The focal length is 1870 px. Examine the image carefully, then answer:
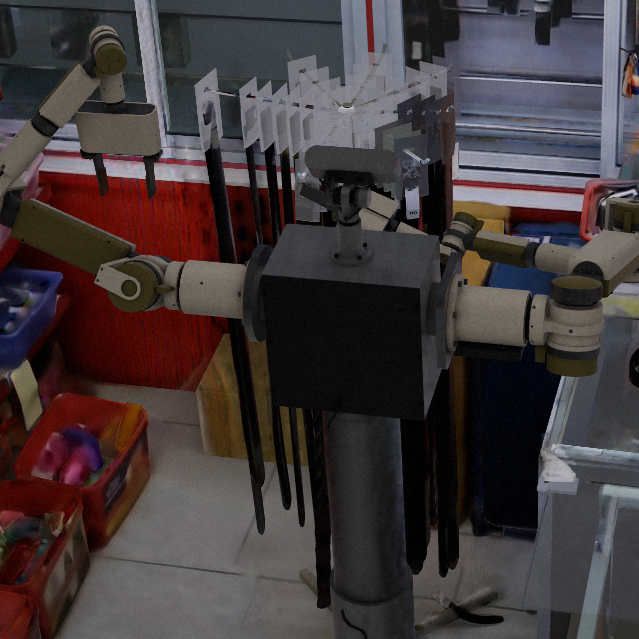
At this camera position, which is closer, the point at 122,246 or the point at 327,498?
the point at 122,246

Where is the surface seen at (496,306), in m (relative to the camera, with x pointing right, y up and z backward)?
(0.291, 0.022, -3.066)

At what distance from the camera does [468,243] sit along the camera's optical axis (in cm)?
355.9

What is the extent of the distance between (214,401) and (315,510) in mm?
1250

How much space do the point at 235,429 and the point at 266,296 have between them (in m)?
2.218

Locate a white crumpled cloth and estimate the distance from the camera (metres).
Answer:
(550, 471), 3.773 metres

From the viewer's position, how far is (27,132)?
325.2cm

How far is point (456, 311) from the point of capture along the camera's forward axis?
307.9 centimetres

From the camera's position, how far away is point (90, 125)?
333.5 centimetres

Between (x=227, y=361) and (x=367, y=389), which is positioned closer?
(x=367, y=389)

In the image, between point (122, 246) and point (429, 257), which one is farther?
point (122, 246)

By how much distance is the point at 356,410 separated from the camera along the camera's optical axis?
3194mm

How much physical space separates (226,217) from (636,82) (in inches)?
45.19

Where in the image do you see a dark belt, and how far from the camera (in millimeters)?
(321, 579), 4165 millimeters

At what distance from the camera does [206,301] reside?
3.190 m

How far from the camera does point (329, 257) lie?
3.114m

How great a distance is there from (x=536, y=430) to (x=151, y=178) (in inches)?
66.62

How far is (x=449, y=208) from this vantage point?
3914 millimetres

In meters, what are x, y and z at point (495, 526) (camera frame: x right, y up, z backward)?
(0.469, -0.553, -4.984)
